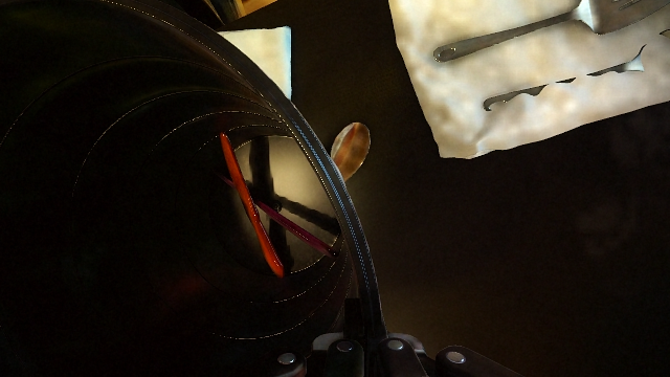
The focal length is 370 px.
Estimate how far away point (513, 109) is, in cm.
42.0
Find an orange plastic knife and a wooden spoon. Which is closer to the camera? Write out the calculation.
Orange plastic knife: pixel (231, 161), depth ~ 37.7 cm
Wooden spoon: pixel (350, 152), depth ~ 48.9 cm
Compare the depths: 37.7 < 48.9
Closer: orange plastic knife
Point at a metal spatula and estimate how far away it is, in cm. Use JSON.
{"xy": [633, 64], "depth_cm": 40.0}
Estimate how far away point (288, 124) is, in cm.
13.1
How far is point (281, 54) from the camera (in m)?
0.477
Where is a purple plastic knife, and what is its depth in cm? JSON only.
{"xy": [274, 216], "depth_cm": 38.4}
